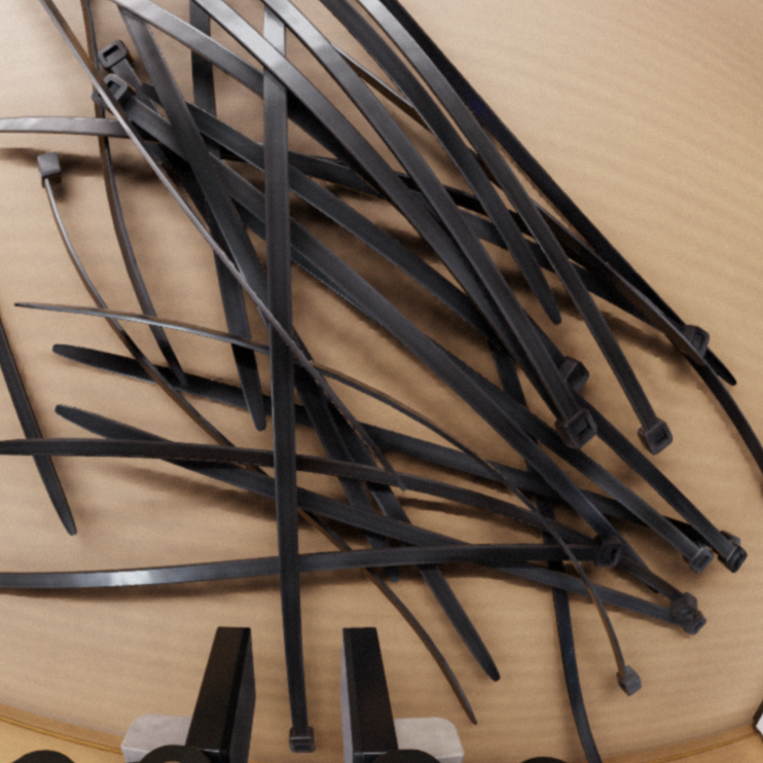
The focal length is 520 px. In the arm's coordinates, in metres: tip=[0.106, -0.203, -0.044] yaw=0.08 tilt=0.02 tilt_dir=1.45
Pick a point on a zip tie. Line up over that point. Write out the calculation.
Zip tie: at (288, 450)
Going straight down, the gripper lands at: (300, 638)
Error right in the picture ≈ -0.002 m
Error up in the picture ≈ 0.048 m
Picture right, in the arm's axes = (cos(yaw), sin(yaw)) = (cos(0.08), sin(0.08)) = (0.997, 0.080)
Picture up, in the arm's axes = (-sin(yaw), cos(yaw)) = (-0.080, 0.997)
Move = error right · picture right + error up · picture up = -0.002 · (0.997, 0.080) + 0.048 · (-0.080, 0.997) = (-0.006, 0.048) m
New position = tip + move = (0.106, -0.203) + (-0.006, 0.048) = (0.100, -0.155) m
Length of the move = √((-0.006)² + 0.048²) = 0.048 m
Already lined up (within 0.02 m)? 0.048 ≥ 0.02, so no
